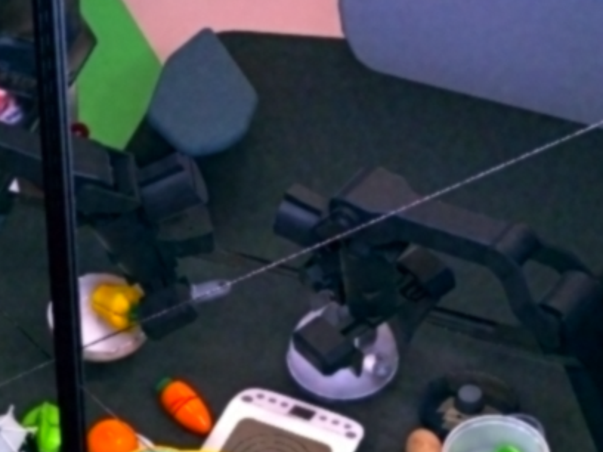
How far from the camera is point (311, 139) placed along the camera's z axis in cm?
485.4

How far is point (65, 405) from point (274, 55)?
156.8 centimetres

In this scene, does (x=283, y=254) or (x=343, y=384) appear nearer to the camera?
(x=343, y=384)

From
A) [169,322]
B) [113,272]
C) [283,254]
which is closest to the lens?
[169,322]

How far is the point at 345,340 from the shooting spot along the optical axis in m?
4.028

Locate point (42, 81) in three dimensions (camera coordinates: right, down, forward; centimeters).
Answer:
(-21.7, -12.0, 316.5)

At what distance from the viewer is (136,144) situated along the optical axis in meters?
4.853

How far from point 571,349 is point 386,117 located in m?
1.102

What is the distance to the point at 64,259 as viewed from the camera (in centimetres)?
331.2

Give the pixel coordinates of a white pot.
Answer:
(476, 437)

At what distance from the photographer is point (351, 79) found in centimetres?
493.7

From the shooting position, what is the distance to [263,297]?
435.7cm

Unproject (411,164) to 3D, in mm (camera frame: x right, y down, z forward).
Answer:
(140, -78, 4823)

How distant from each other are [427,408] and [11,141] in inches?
22.83

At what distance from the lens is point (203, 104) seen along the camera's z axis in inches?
189.89

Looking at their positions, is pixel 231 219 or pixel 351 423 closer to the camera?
pixel 351 423

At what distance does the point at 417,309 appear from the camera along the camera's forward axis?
4.087 m

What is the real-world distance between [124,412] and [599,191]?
33.14 inches
